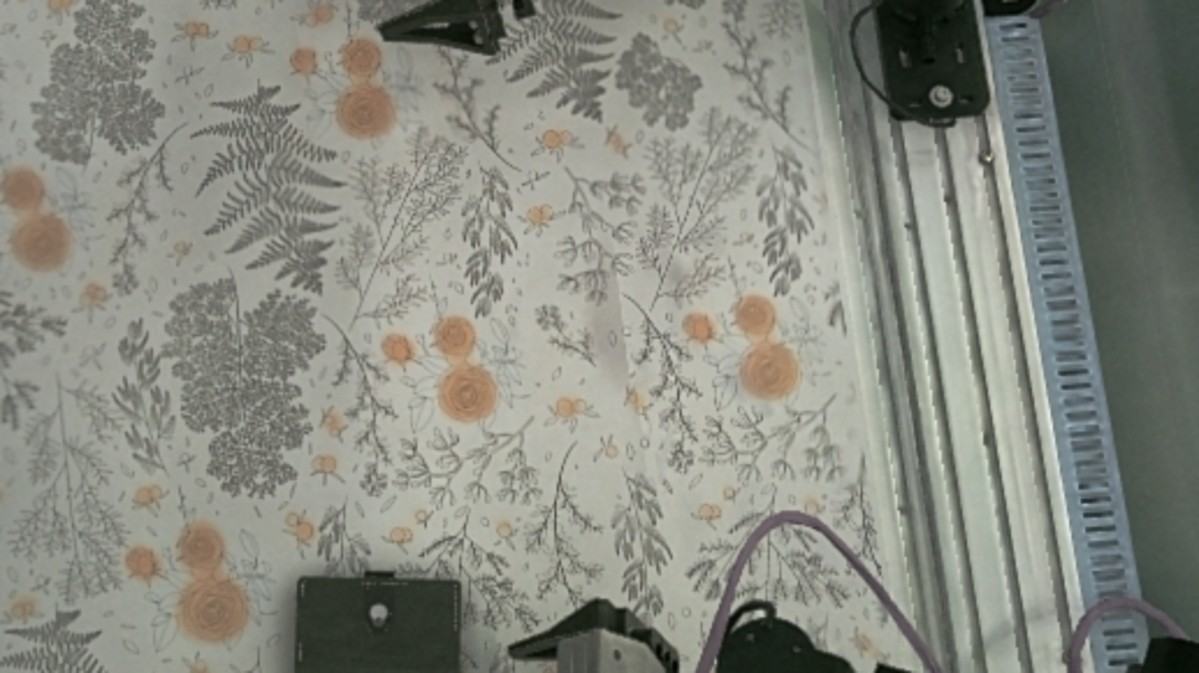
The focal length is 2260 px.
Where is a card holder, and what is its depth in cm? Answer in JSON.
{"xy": [381, 641], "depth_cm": 144.1}
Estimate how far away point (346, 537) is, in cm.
148.1
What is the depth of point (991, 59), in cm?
159.7
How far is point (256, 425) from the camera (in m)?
1.50
